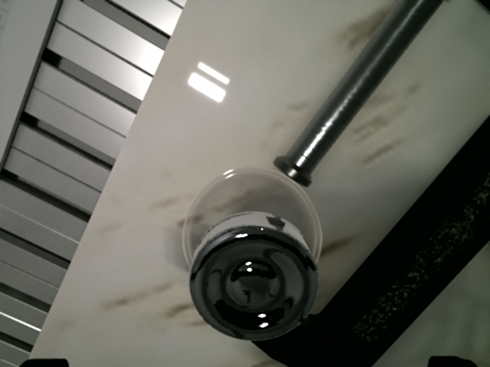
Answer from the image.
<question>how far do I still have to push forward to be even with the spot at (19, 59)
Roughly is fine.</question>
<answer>11 cm</answer>
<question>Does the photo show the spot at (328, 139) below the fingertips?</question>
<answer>No</answer>
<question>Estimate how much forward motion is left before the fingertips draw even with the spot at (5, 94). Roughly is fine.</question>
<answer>11 cm</answer>
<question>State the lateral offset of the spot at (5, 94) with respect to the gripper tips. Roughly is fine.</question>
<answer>15 cm left</answer>
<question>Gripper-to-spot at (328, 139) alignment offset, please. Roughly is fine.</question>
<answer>4 cm right and 5 cm up</answer>
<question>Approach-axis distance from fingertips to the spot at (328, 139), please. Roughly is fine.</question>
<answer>8 cm</answer>
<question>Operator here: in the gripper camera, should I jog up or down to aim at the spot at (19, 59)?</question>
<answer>Up</answer>
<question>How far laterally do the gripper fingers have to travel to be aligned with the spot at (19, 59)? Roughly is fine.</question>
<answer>14 cm left</answer>
